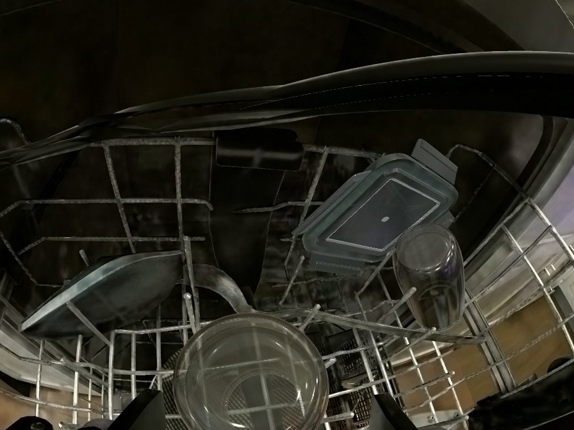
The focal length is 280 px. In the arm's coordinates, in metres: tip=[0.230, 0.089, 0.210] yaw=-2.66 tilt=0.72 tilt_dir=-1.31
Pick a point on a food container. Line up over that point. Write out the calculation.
Food container: at (379, 194)
Spot straight below the gripper: (234, 425)
Gap right in the picture: about 0.098 m
Gap up in the picture: about 0.171 m
Picture right, in the arm's axes = (cos(yaw), sin(yaw)) = (cos(-2.66), sin(-2.66)) = (-0.886, -0.463)
Picture up, in the arm's axes = (-sin(yaw), cos(yaw)) = (0.463, -0.886)
Move = gap right * picture right + gap up * picture up = 0.098 * (-0.886, -0.463) + 0.171 * (0.463, -0.886) = (-0.008, -0.197) m
Goal = tip + move = (0.230, 0.089) + (-0.008, -0.197) = (0.222, -0.108) m
Distance to move = sqrt((-0.008)^2 + (-0.197)^2) = 0.197 m
Lined up already (within 0.02 m)? 0.197 >= 0.02, so no
